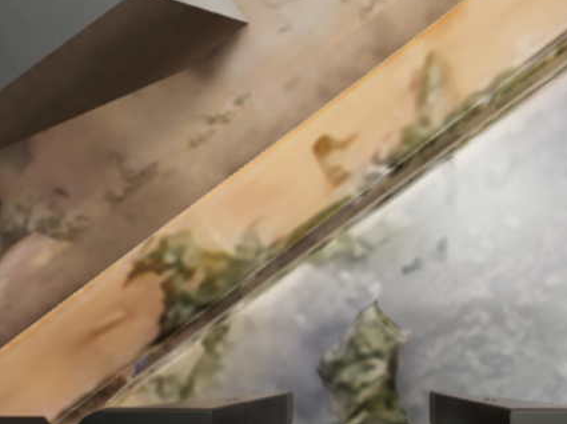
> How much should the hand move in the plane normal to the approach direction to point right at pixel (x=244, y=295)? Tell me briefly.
Move 5 centimetres to the left and 3 centimetres up.
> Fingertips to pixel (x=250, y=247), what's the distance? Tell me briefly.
Close to 8 centimetres.
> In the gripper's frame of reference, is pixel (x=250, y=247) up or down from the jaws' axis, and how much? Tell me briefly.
Move 5 centimetres up.
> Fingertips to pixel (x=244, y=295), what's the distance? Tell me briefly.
Close to 7 centimetres.
